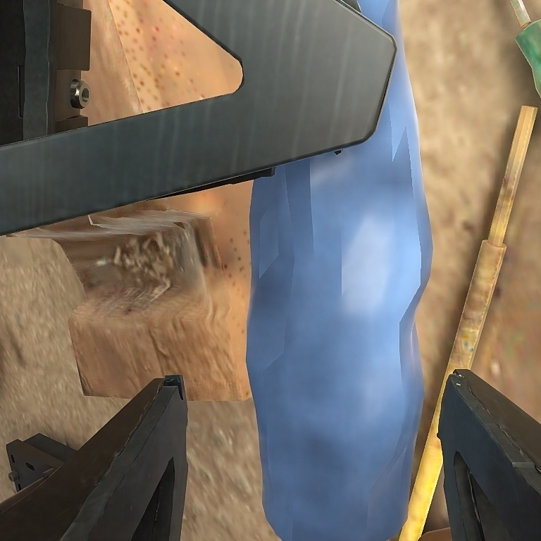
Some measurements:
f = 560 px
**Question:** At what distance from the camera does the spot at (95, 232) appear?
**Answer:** The depth is 32 centimeters.

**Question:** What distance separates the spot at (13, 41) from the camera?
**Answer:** The depth is 10 centimeters.

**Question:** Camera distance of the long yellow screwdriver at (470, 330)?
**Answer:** 28 centimeters from the camera.

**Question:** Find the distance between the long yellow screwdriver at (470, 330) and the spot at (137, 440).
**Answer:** Roughly 24 centimeters.

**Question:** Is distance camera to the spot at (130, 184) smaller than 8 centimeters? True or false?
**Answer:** true

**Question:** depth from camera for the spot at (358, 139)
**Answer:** The camera is 6 centimeters from the spot at (358, 139).

